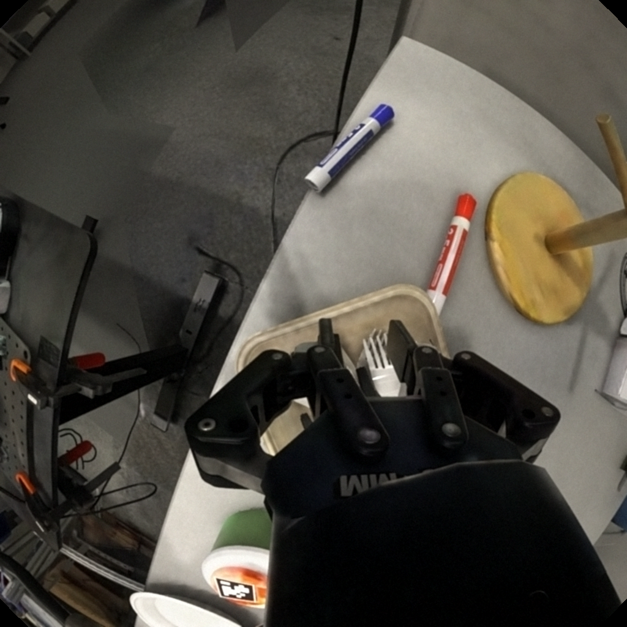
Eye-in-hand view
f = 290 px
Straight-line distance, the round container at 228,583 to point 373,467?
Around 9.9 inches.
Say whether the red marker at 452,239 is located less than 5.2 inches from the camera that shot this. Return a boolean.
False
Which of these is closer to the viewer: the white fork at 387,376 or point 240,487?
Point 240,487.
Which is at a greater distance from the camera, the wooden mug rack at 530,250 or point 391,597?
The wooden mug rack at 530,250.
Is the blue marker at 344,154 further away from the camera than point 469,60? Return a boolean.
False
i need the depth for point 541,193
Around 8.9 inches.
